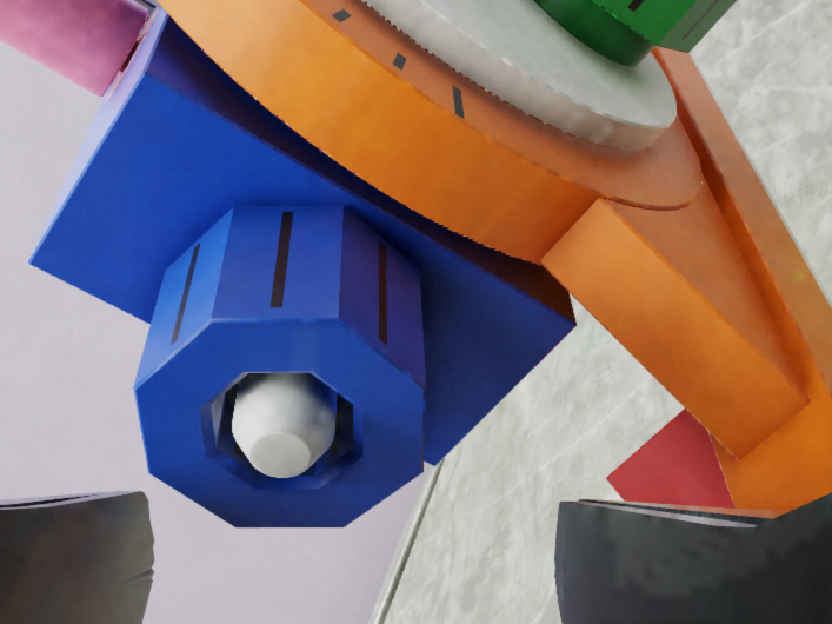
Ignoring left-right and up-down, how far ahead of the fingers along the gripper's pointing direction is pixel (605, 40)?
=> That'd be 5.2 cm.
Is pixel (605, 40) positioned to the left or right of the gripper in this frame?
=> That's right.
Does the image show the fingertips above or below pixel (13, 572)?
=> In the image, the fingertips are above pixel (13, 572).
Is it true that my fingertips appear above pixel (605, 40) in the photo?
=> No.
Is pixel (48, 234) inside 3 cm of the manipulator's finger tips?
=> no
